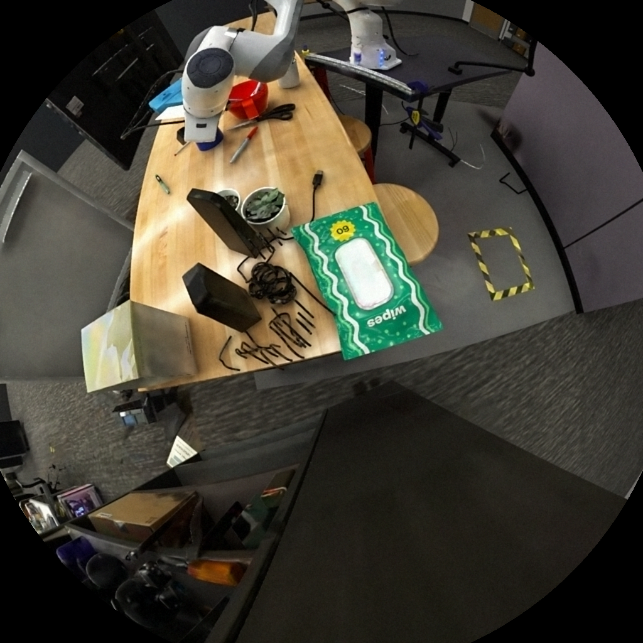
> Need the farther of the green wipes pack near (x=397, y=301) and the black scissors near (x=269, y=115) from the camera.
black scissors
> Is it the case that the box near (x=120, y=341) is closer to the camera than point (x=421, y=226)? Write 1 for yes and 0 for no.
1
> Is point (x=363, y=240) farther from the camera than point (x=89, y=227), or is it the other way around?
point (x=89, y=227)
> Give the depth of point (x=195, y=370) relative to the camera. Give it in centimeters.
40.2
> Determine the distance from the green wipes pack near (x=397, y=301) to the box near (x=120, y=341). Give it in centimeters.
41.0
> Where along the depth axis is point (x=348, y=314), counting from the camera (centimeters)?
36.5
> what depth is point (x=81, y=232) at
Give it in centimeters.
88.2
